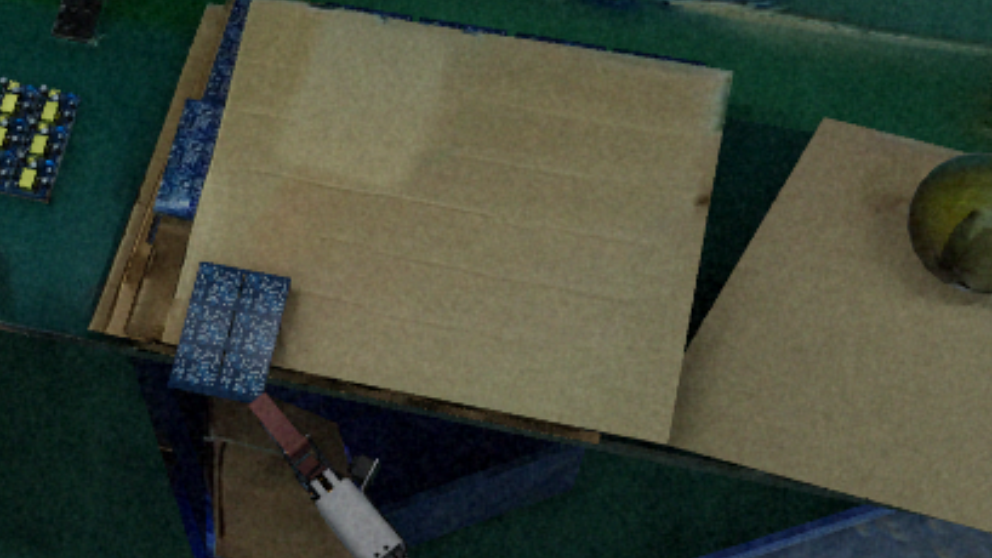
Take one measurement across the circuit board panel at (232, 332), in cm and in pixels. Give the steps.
Real size: about 9.7 cm
Endpoints: (184, 321), (276, 343)
Apparent size = sqrt((276 - 184)^2 + (343 - 321)^2) = 95 px
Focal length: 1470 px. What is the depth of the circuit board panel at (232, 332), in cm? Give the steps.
Depth = focal length * real size / apparent size = 1470 * 9.7 / 95 = 150.1 cm
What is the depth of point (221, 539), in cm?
181.3
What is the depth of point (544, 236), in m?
1.487
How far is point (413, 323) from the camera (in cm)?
147.7
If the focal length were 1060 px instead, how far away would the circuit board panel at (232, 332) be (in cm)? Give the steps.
Depth = focal length * real size / apparent size = 1060 * 9.7 / 95 = 108.2 cm
